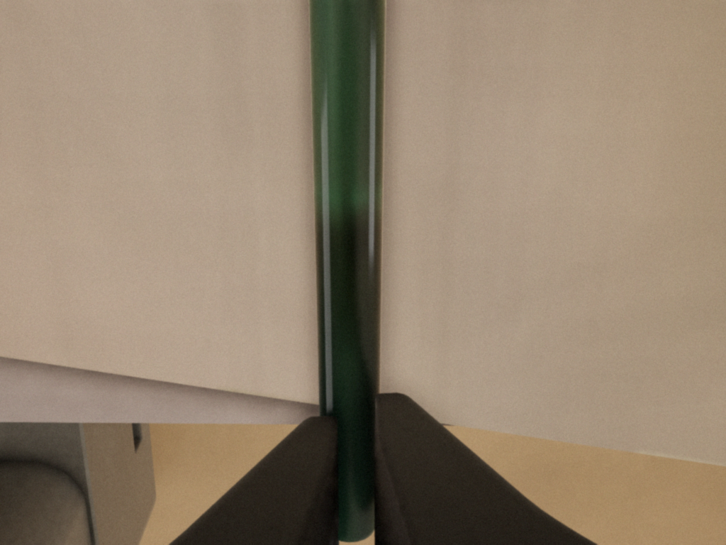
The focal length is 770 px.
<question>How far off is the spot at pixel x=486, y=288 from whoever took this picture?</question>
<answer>Around 84 millimetres</answer>
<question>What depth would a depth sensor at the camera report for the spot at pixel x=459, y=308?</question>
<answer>Around 85 millimetres</answer>
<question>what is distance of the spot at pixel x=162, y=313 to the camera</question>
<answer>Around 85 millimetres</answer>
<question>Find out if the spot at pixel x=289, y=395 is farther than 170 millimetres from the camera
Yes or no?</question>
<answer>No</answer>
